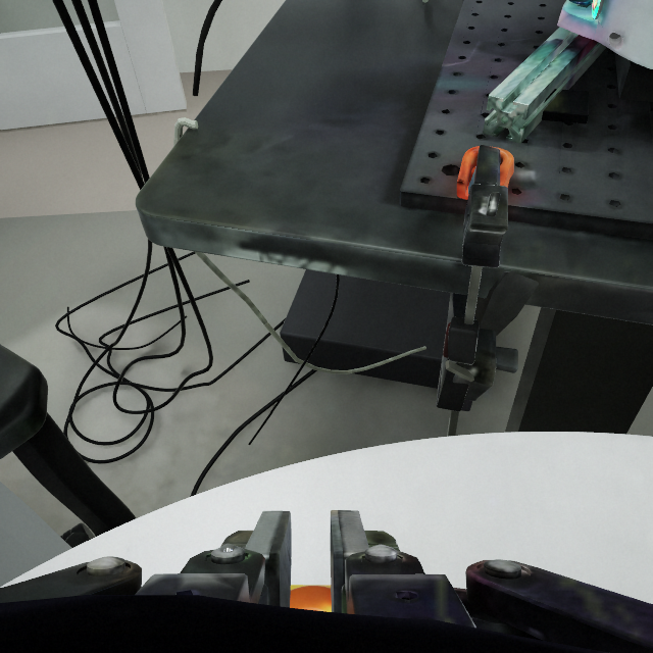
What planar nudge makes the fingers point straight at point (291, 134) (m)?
left by 0.020 m and up by 0.199 m
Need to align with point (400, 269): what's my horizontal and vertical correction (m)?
right by 0.044 m and up by 0.097 m
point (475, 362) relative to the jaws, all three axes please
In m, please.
right by 0.083 m, up by 0.047 m and forward by 0.184 m
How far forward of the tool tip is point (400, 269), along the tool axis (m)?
0.187 m
